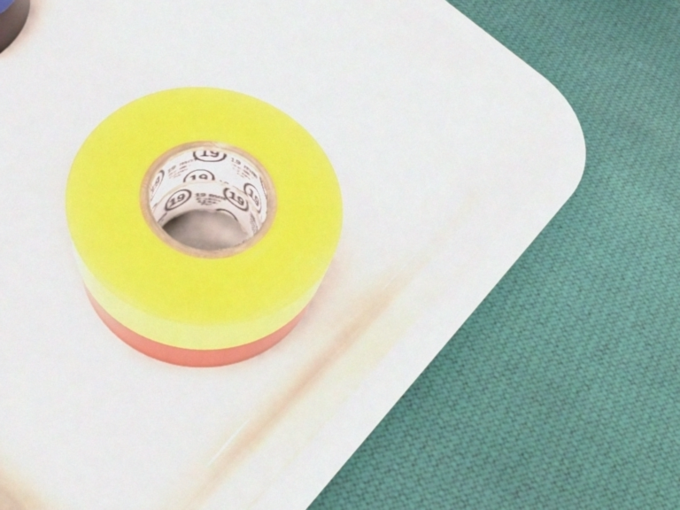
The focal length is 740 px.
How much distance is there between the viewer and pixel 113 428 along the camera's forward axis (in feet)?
0.68

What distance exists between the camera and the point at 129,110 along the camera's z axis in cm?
20.9

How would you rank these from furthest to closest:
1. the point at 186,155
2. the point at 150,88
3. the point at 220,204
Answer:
the point at 150,88 → the point at 220,204 → the point at 186,155

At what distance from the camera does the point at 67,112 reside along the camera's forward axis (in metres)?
0.25

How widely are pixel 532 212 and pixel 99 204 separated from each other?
0.12m

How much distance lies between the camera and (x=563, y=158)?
9.13 inches

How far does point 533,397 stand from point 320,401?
81 mm

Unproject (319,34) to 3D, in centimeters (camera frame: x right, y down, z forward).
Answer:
(-0.8, -8.3, 27.9)

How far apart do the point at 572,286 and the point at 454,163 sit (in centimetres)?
6.1

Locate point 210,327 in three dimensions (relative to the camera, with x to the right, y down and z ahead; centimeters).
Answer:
(-3.3, 1.8, 18.8)

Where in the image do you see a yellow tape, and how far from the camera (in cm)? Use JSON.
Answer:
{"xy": [165, 141], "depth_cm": 20.8}

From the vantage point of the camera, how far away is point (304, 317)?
23.6 centimetres

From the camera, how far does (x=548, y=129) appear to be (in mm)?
242

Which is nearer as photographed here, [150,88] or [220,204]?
[220,204]

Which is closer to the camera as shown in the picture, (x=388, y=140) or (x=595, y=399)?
(x=595, y=399)

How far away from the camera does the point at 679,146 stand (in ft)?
1.00

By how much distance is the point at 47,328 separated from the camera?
0.22 meters

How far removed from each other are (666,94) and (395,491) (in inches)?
8.27
